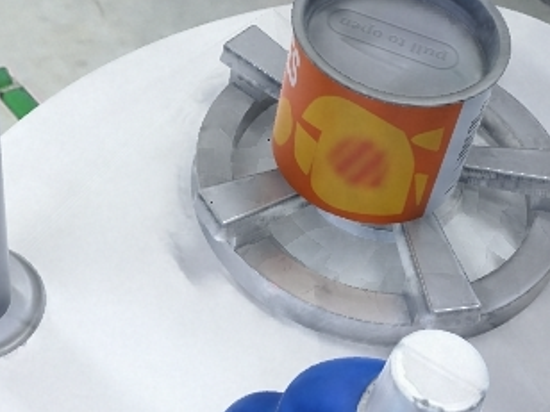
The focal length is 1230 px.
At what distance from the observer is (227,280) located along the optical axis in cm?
40.1

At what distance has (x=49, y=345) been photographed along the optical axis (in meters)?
0.377

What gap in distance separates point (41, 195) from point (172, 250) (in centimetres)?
4.9

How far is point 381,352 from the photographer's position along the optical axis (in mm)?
391

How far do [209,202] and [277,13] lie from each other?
12.9 centimetres

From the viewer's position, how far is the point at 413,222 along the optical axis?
0.394m

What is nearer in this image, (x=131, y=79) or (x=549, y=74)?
(x=131, y=79)

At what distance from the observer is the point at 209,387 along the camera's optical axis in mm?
374

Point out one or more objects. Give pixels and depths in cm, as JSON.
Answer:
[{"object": "labelled can", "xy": [349, 141], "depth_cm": 36.5}]

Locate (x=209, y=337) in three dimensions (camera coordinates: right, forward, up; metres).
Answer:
(-0.020, 0.386, -0.041)

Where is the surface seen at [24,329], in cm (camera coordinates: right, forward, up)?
(-7.7, 37.6, -3.8)

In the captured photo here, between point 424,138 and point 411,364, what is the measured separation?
136 mm

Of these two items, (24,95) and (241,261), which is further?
(24,95)

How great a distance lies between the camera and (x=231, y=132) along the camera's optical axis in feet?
1.406

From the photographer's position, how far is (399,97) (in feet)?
1.143

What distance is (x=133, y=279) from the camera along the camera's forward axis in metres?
0.397

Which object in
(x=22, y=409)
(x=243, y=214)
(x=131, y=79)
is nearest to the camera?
(x=22, y=409)

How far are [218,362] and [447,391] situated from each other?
156mm
